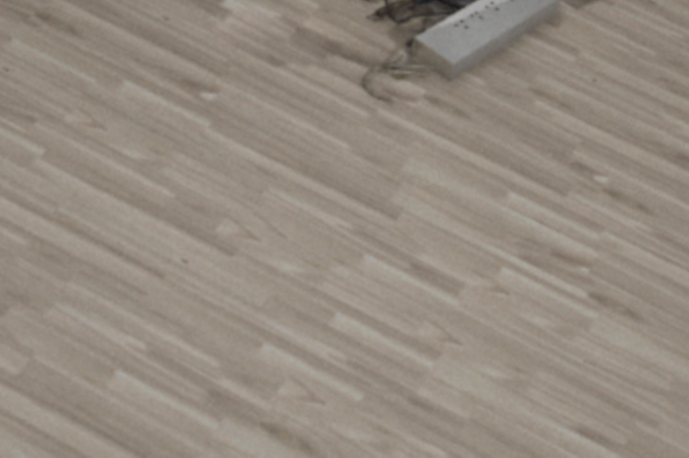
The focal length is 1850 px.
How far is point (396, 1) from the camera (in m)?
3.681
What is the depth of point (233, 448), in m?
2.747
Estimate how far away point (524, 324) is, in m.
3.075
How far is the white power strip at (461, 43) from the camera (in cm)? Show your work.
Actual size ≈ 11.1 cm
Edge pixels: (446, 18), (475, 65)
Size in pixels = √((475 - 446)² + (65 - 18)²) = 55 px
Distance from the camera = focal length × actual size / size in pixels = 1850 × 11.1 / 55 = 373.4 cm
